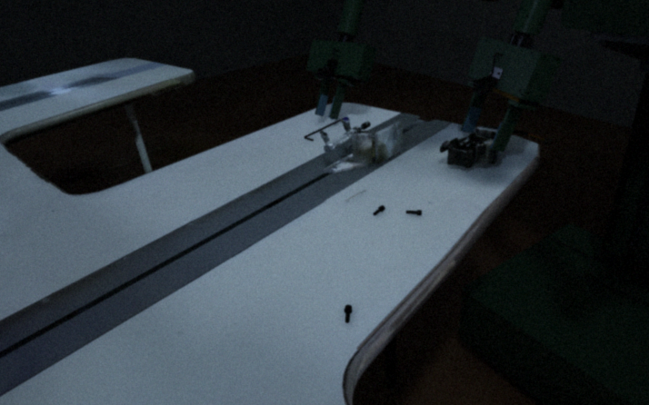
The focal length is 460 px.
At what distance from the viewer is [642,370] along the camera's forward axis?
1.049 m

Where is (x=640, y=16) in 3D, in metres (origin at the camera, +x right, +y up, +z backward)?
(0.541, 0.319, -0.804)

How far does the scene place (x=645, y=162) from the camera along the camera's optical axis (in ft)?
3.782

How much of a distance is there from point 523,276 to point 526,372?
26.8 cm

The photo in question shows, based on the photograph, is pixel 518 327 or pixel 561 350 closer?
pixel 561 350

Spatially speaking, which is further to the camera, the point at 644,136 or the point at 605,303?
the point at 605,303

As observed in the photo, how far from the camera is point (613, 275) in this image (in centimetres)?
129.6

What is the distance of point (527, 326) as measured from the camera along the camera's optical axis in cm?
118.7

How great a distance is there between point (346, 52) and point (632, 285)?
3.220 feet

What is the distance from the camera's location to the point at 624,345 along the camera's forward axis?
111.0 cm

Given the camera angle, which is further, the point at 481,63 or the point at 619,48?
the point at 619,48

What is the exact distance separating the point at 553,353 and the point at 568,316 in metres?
0.136

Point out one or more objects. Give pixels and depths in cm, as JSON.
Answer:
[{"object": "silver bracket", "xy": [366, 152], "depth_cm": 85.8}]

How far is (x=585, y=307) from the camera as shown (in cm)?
122.4

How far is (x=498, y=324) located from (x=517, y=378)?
157 millimetres

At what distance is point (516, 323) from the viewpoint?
3.930 ft

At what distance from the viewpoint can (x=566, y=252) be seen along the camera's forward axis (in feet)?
4.662

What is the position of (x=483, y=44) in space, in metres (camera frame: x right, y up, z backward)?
(0.274, 0.274, -0.806)
